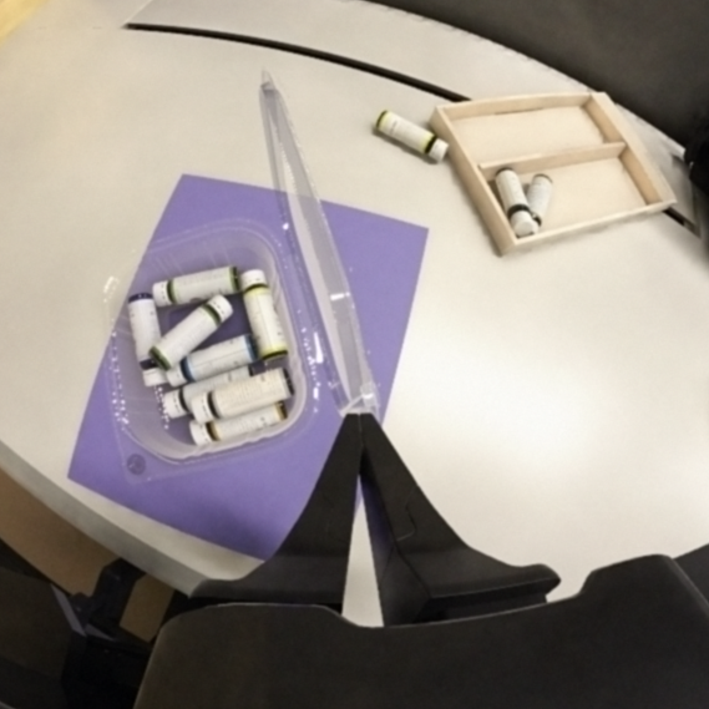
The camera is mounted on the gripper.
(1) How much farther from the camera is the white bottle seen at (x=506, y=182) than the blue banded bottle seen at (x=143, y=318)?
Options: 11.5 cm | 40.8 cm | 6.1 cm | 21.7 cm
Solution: 6.1 cm
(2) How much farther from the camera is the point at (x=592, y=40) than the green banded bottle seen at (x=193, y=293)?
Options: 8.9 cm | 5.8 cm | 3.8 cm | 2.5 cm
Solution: 5.8 cm
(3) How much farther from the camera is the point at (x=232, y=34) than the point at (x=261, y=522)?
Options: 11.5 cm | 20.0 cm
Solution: 11.5 cm
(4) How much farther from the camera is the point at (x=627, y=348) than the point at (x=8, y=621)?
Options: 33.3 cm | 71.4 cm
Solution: 33.3 cm
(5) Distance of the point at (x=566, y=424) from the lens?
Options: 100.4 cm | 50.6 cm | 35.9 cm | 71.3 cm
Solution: 35.9 cm
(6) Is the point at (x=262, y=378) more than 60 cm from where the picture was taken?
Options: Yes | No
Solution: No
